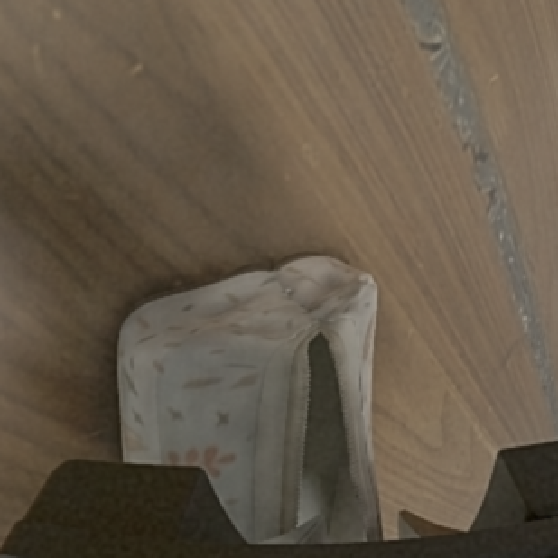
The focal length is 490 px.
> Answer this for the image: the point at <345, 0> closer to the camera than the point at <465, 493>? Write 1 for yes and 0 for no.
1
> Now determine: the point at <517, 176> or the point at <302, 73>, which is farther from the camera? Answer in a sentence.
Of the point at <517, 176> and the point at <302, 73>, the more distant from the viewpoint is the point at <517, 176>.
> Say the depth of the point at <331, 235>. Answer in a sentence.
Relative to the camera, the point at <331, 235> sits at a depth of 152 millimetres.
> Tell me whether the point at <329, 89> is closer to the camera than the point at <55, 29>. Write 1 for yes and 0 for no.
0
> Please estimate how far the point at <465, 493> lies from the point at <55, 29>. Answer in a sentence.
As the crow flies, the point at <465, 493> to the point at <55, 29> is 339 millimetres.
